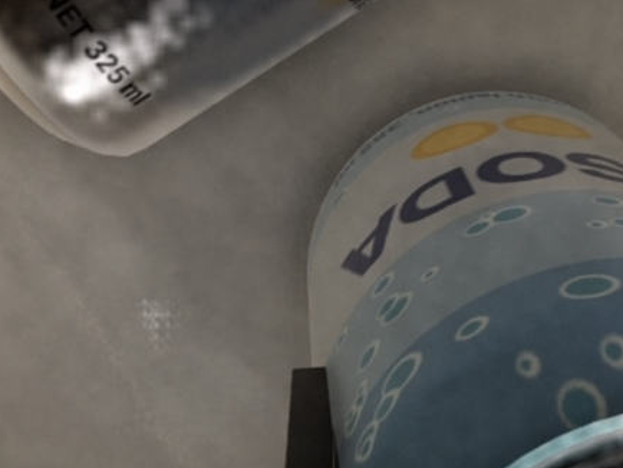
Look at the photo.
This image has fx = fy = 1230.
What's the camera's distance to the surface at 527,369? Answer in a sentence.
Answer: The depth of the surface at 527,369 is 11.5 cm.
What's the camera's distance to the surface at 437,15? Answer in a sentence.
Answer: The depth of the surface at 437,15 is 22.2 cm.
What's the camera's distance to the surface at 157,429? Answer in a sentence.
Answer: The depth of the surface at 157,429 is 24.7 cm.
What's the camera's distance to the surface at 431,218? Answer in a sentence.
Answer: The depth of the surface at 431,218 is 15.9 cm.
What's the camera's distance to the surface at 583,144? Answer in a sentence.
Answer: The depth of the surface at 583,144 is 17.8 cm.
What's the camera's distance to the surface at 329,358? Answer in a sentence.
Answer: The depth of the surface at 329,358 is 15.9 cm.
